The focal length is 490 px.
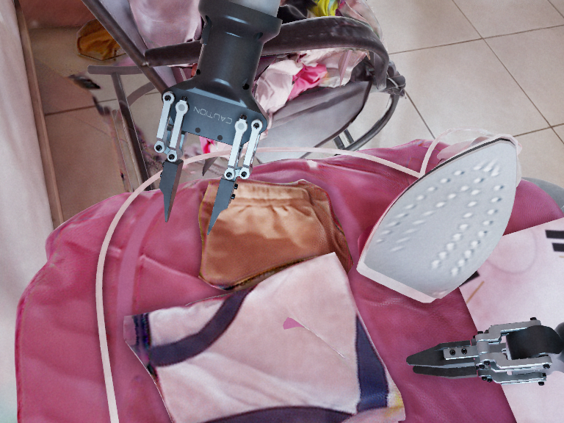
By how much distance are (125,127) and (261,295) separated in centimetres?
85.3

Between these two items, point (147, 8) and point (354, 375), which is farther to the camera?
point (147, 8)

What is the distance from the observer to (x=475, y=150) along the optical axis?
0.409 metres

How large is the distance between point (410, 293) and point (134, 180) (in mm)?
993

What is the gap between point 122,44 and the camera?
2.422 feet

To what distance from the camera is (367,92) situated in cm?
102.0

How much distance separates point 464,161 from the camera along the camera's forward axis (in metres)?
0.416

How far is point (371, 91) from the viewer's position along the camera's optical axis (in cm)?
107.1

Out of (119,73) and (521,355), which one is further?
(119,73)

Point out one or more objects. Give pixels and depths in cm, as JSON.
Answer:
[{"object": "cord", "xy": [111, 410], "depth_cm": 41.8}, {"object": "crumpled pink garment", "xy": [307, 80], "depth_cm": 96.7}]

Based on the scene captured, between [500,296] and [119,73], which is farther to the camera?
[119,73]

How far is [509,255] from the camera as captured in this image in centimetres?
59.8

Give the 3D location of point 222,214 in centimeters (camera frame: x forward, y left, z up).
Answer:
(55.9, 6.8, -0.3)

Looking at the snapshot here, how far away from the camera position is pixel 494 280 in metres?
0.577

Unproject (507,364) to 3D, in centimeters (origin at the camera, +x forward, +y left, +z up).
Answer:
(41.6, -19.0, -12.9)

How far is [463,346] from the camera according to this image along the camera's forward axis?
44.4 centimetres

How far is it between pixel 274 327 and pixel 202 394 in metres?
0.102

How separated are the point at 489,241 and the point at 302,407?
9.27 inches
